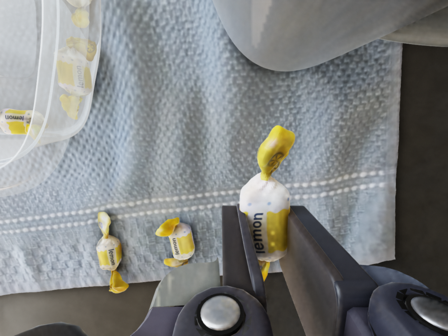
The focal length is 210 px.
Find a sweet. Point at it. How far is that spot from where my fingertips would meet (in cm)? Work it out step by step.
Where the fingertips would meet: pixel (260, 232), depth ≈ 7.2 cm
Sweet: pixel (267, 200), depth ≈ 5.8 cm
Ahead = object depth - fingertip depth = 5.8 - 7.2 = -1.4 cm
Right of the fingertips ≈ 0.0 cm
Down from the fingertips ≈ -1.3 cm
Total distance = √(ahead² + right² + down²) = √((-1.4)² + 0.0² + (-1.3)²) = 1.9 cm
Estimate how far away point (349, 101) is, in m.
0.12
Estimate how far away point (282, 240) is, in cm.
6.0
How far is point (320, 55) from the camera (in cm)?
7.2
